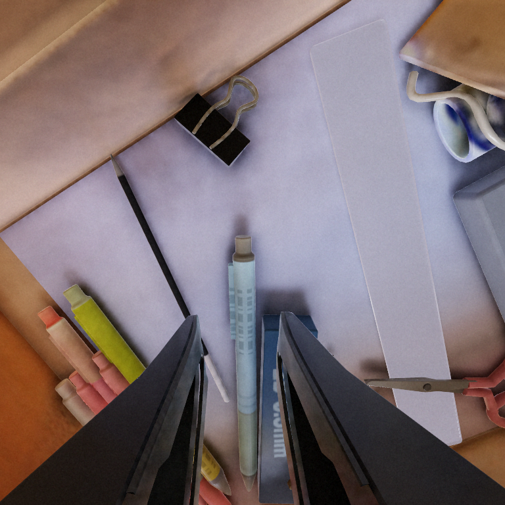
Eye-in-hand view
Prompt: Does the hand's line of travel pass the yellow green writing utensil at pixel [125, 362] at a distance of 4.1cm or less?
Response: no

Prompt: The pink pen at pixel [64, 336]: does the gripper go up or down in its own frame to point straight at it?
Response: down

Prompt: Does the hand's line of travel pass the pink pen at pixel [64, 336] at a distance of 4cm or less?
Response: no

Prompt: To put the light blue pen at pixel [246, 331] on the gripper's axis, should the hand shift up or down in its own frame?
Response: down

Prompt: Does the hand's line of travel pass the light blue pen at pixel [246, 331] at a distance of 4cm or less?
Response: yes

